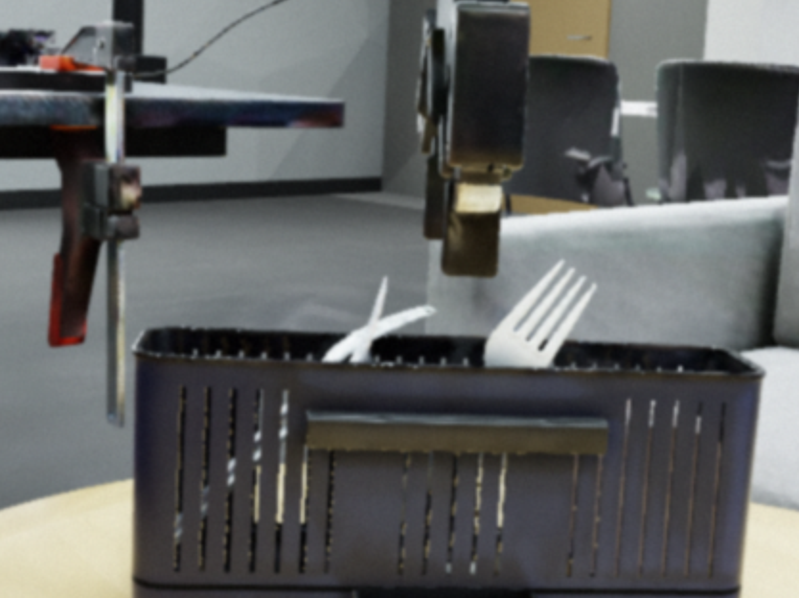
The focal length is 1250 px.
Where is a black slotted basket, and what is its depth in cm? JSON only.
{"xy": [552, 418], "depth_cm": 50.5}
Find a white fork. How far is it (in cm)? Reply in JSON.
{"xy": [520, 353], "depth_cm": 50.7}
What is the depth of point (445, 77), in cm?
50.0
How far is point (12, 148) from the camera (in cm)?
84.0
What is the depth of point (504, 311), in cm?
137.6
